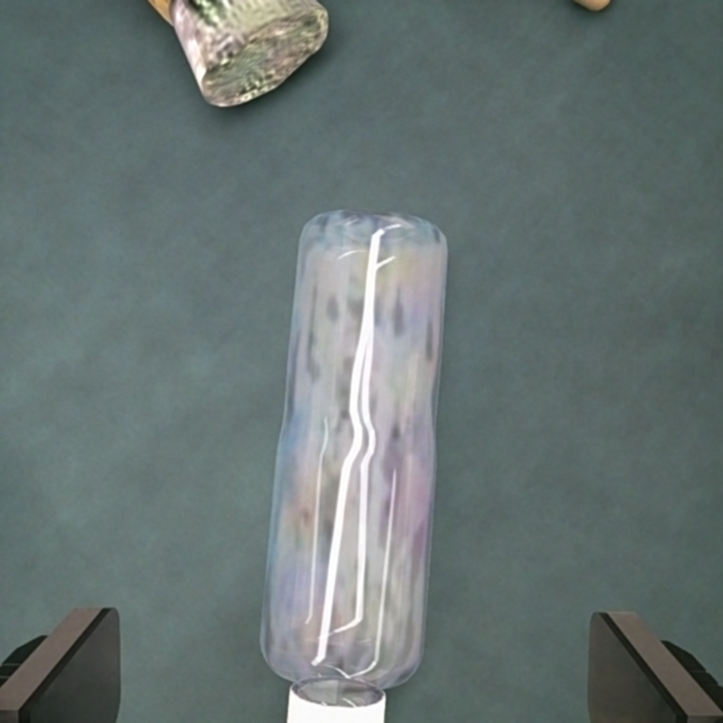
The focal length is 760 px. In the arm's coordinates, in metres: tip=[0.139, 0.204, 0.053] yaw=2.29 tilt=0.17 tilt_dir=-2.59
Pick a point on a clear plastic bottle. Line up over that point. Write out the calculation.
Clear plastic bottle: pixel (318, 639)
Spot straight below the gripper: (347, 558)
Error right in the picture ≈ -0.008 m
Error up in the picture ≈ -0.025 m
Picture right, in the arm's axes = (cos(yaw), sin(yaw)) = (cos(2.29), sin(2.29)) = (-0.659, 0.752)
Picture up, in the arm's axes = (-sin(yaw), cos(yaw)) = (-0.752, -0.659)
Move = error right × picture right + error up × picture up = -0.008 × (-0.659, 0.752) + (-0.025) × (-0.752, -0.659) = (0.024, 0.010) m
Goal = tip + move = (0.139, 0.204) + (0.024, 0.010) = (0.163, 0.214) m
Length of the move = √(0.024² + 0.010²) = 0.026 m
Lined up to begin with (within 0.02 m)? 0.026 ≥ 0.02, so no
